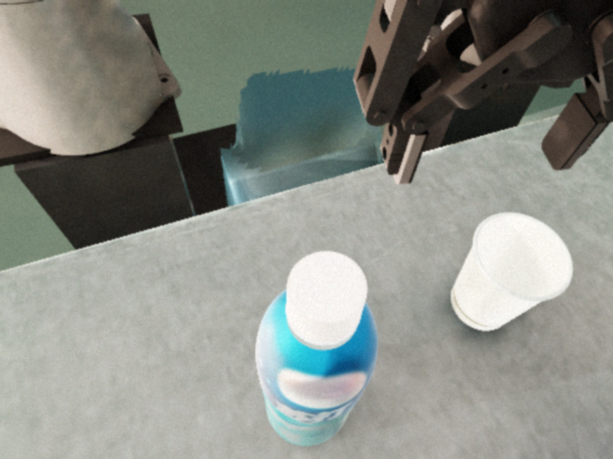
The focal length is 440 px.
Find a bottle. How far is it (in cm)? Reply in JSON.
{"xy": [320, 394], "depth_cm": 18.7}
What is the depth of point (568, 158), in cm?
23.2
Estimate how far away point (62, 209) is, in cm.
46.8
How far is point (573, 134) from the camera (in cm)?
22.7
